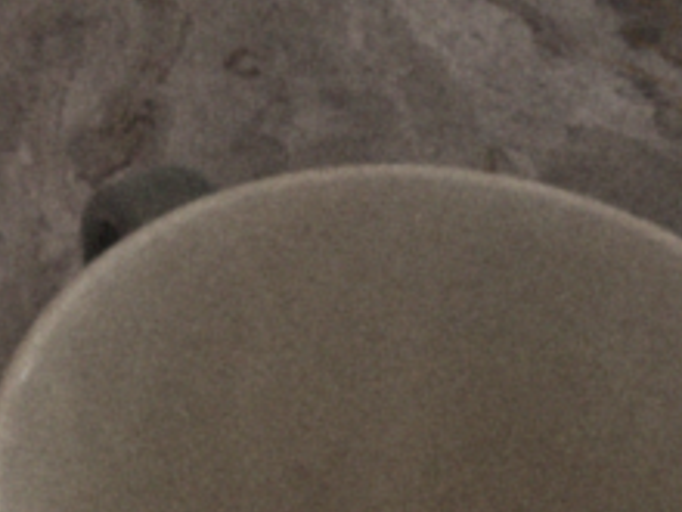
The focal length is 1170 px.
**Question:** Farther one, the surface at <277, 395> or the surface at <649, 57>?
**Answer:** the surface at <649, 57>

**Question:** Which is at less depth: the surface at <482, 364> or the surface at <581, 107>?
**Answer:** the surface at <482, 364>

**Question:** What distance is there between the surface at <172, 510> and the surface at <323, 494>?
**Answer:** approx. 25 millimeters

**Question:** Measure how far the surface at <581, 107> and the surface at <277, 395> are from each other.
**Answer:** approx. 207 millimeters

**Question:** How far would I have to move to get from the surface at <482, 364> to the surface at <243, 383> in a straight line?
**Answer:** approx. 30 millimeters

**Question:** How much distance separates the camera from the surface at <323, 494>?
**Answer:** approx. 163 millimeters

